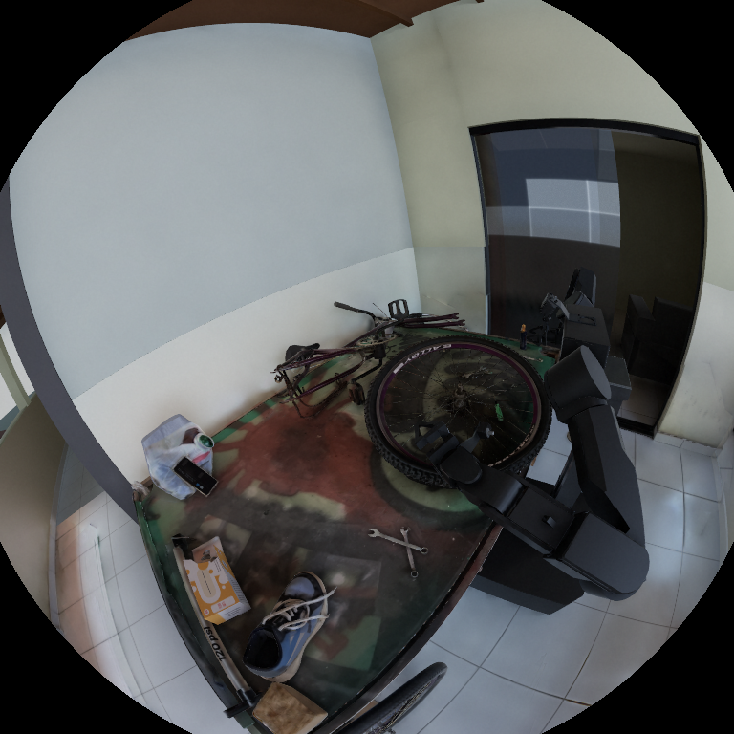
Looking through the camera, the plastic bag near (178,438) is about 32.8 inches away.
The depth of the sneaker near (281,642) is 13.1 inches.
Out of the surface at (428,161) and the surface at (295,441), closest to the camera is the surface at (295,441).
From where the picture was taken, the black tire near (540,401) is about 31.9 inches away.
From the lens, the yellow-white cardboard box near (207,574) is about 19.4 inches away.
Of the surface at (454,149) and the surface at (233,210), the more distant from the viewpoint is the surface at (454,149).
